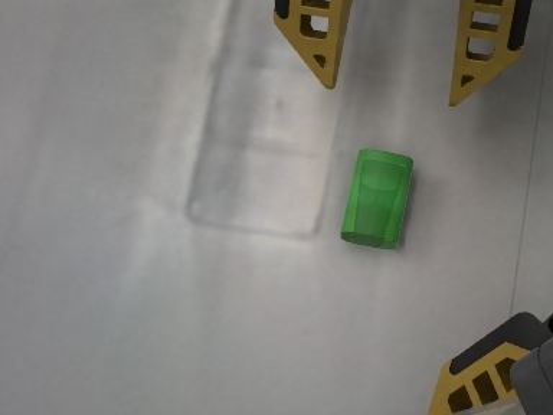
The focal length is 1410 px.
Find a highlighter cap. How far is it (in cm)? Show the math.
Pixel: (383, 179)
Endpoints: (348, 193), (405, 204)
Size in the image = sqrt((405 - 348)^2 + (204 - 193)^2) = 58 px
Actual size ≈ 2.4 cm
Distance from the camera = focal length * actual size / size in the image = 1410 * 2.4 / 58 = 58.3 cm
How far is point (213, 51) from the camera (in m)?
0.620
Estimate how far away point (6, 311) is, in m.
0.569
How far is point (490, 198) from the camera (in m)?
0.592
